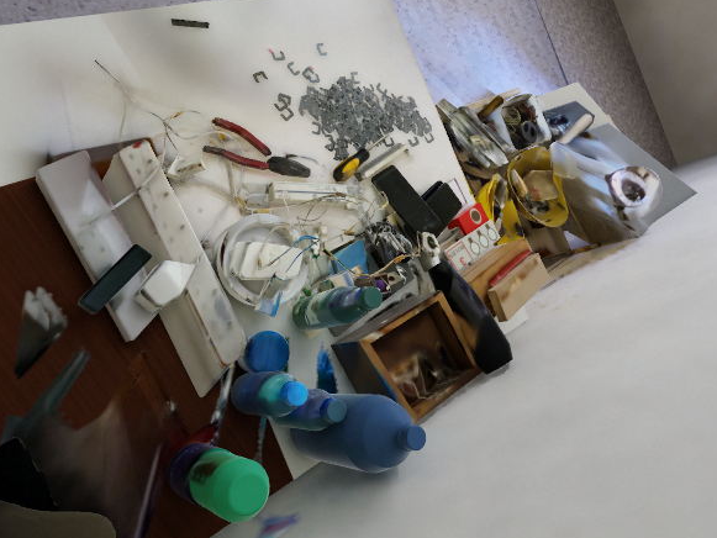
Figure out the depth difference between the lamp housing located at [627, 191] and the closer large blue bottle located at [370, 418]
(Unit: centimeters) approx. 89.0 centimeters
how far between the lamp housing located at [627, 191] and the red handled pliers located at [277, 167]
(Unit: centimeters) approx. 115.2 centimeters
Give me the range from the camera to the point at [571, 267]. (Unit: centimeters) approx. 161.5 centimeters
